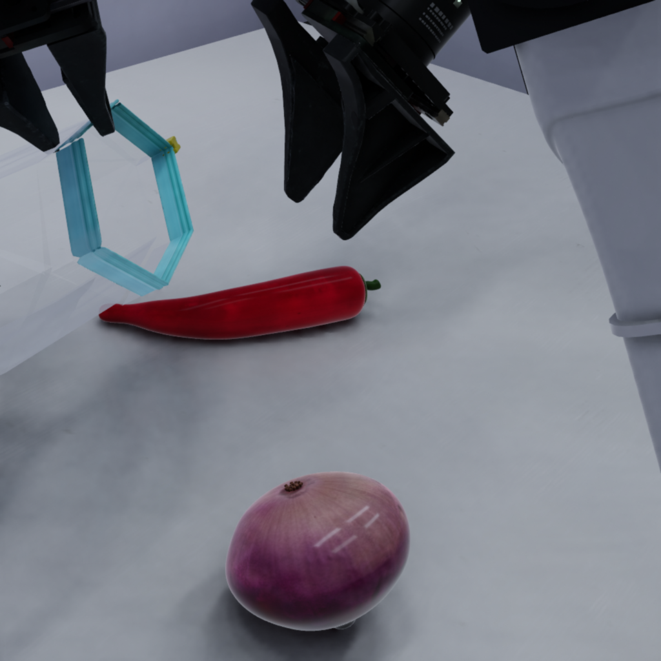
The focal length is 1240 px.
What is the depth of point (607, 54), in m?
0.243
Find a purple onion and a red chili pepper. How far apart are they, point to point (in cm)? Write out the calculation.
Purple onion: pixel (325, 525), depth ≈ 50.0 cm
Red chili pepper: pixel (288, 297), depth ≈ 74.0 cm
Gap in the image plane ≈ 10.1 cm
Depth gap = 74.0 - 50.0 = 24.0 cm
Distance = sqrt(gap in the image plane^2 + depth gap^2) = sqrt(10.1^2 + 24.0^2) = 26.0 cm
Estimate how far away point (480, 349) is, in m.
0.772
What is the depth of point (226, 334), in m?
0.733
